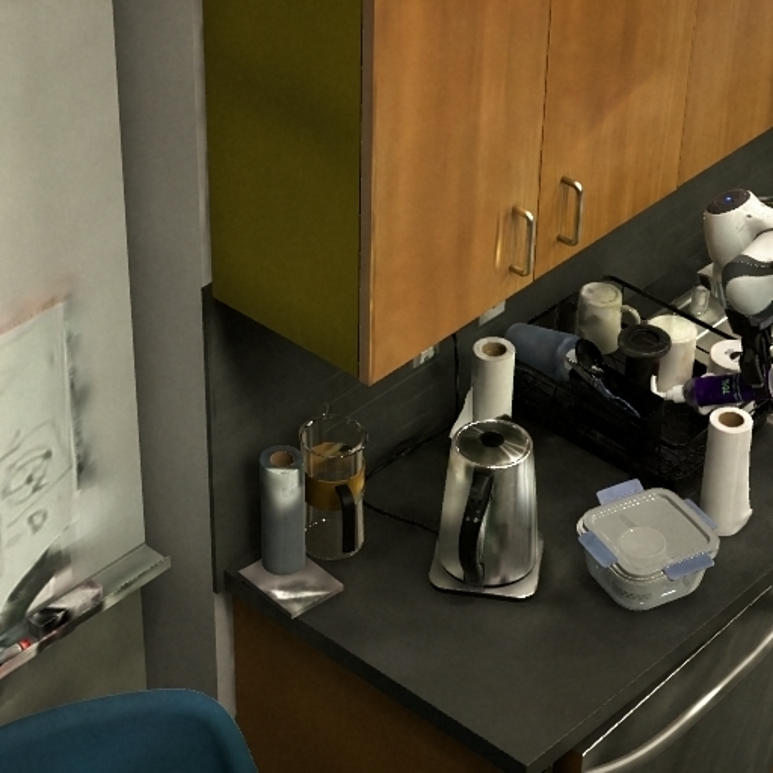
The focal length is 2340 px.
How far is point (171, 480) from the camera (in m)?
3.547
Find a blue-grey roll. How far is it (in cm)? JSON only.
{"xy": [281, 556], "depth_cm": 352.9}
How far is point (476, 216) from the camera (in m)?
3.140
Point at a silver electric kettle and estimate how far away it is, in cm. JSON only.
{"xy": [503, 467], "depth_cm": 341.4}
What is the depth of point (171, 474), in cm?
354.0
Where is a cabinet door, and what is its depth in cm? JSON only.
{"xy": [598, 86], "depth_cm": 323.8}
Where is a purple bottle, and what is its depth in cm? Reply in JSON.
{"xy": [731, 385], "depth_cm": 368.1}
